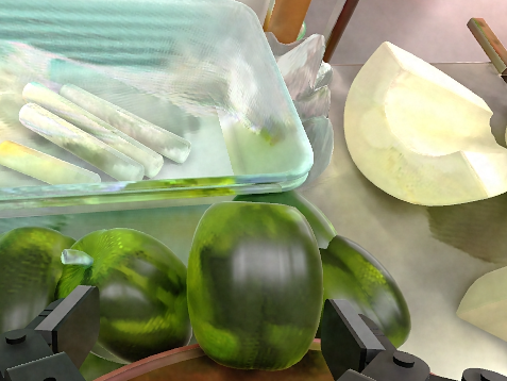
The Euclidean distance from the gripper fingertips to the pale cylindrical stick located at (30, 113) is 30 centimetres.
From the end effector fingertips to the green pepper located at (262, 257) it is 7 centimetres.
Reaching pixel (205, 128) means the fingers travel 1 centimetre left, 8 centimetres up and 29 centimetres forward.
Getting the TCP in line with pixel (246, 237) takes 2 centimetres right and 1 centimetre up.
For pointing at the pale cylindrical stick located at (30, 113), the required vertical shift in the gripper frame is up.
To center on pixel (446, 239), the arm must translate right.
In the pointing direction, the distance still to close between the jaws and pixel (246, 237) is 6 centimetres.
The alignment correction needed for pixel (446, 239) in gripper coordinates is 24 centimetres right and 4 centimetres down.
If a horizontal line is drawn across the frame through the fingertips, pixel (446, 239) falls above it.
